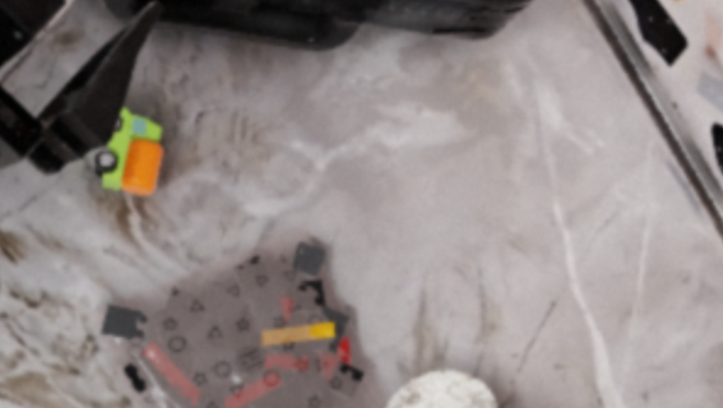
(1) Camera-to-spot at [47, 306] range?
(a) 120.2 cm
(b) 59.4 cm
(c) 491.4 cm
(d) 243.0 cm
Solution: (b)
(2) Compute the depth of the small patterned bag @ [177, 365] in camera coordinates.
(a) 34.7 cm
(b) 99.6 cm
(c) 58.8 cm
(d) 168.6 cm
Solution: (c)
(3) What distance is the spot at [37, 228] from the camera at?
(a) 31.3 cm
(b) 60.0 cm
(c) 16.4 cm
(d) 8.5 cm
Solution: (b)
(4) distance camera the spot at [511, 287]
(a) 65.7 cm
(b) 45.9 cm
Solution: (a)
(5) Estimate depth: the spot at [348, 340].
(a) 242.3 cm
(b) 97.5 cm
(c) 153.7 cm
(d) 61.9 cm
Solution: (d)
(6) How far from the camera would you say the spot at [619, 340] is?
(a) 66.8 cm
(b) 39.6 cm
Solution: (a)
